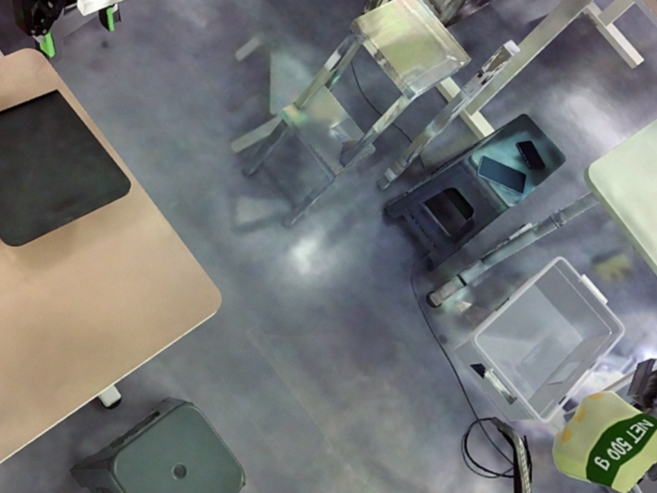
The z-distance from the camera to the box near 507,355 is 7.9 ft.
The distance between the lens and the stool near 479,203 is 7.0 ft.
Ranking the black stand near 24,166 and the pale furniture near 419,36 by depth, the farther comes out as the pale furniture.
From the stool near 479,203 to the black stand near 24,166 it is 4.7 ft.
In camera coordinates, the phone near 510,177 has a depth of 6.8 ft.
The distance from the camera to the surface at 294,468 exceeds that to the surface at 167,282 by 2.8 ft.
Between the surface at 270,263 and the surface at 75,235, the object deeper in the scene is the surface at 270,263.
